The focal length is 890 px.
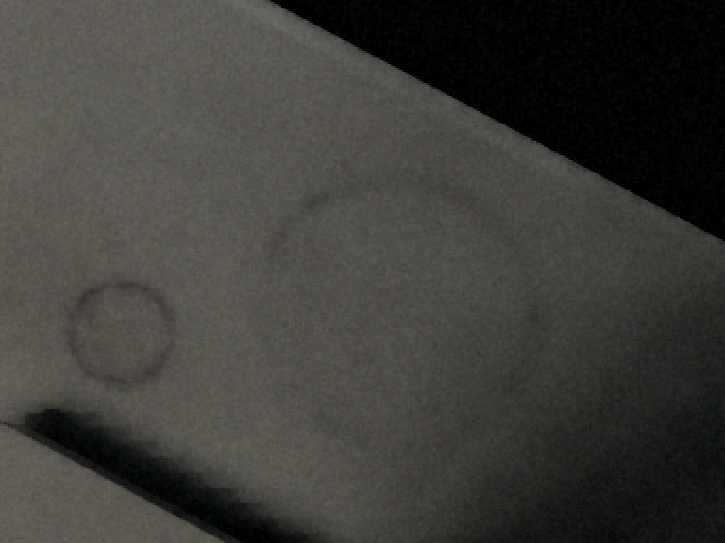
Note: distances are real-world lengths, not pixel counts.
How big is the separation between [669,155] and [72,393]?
5.96 inches

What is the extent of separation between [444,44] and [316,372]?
8.7 cm

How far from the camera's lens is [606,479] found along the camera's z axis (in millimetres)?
198

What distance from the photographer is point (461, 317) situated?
20.2 cm

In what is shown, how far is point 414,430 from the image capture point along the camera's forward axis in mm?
196

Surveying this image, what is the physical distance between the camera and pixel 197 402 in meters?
0.193

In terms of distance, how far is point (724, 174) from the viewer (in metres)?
0.223

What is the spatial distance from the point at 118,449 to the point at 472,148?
4.16 inches

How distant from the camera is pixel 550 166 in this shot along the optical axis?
212 millimetres

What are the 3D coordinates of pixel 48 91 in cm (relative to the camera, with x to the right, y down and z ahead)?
(-7.2, -4.1, 20.3)

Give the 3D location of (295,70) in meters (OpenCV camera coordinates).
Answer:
(-0.016, -0.046, 0.210)

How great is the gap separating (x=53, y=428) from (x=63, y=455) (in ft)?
0.051

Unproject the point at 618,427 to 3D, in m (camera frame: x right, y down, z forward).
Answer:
(0.057, 0.035, 0.201)

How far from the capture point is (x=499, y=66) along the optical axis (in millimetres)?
223

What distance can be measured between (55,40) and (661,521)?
0.175m

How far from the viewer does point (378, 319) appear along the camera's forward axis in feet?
0.657

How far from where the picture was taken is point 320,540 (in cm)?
18.9
